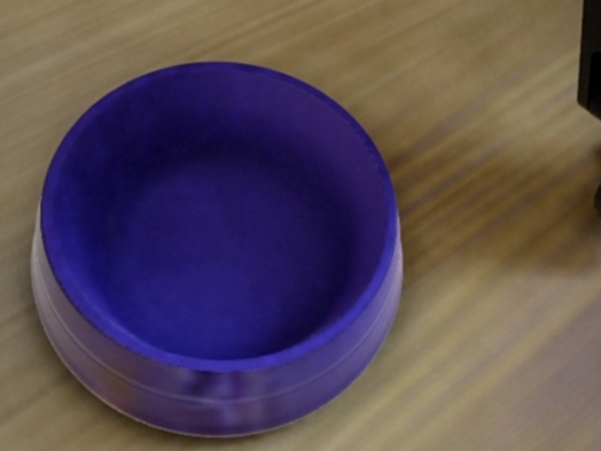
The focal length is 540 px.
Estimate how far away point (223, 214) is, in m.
0.19
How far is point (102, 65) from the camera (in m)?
0.21
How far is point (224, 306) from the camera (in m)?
0.17
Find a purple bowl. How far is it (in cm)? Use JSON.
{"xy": [287, 261], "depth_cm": 18.1}
